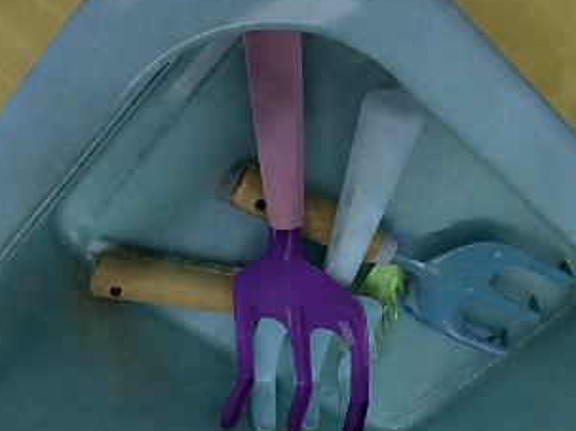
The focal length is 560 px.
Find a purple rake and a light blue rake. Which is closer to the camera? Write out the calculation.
Purple rake: pixel (272, 278), depth ≈ 27.8 cm
Light blue rake: pixel (384, 156), depth ≈ 22.2 cm
Compare the depths: 22.2 < 27.8
Answer: light blue rake
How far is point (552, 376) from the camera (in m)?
0.334
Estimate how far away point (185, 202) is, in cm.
28.8
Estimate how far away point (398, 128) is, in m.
0.213
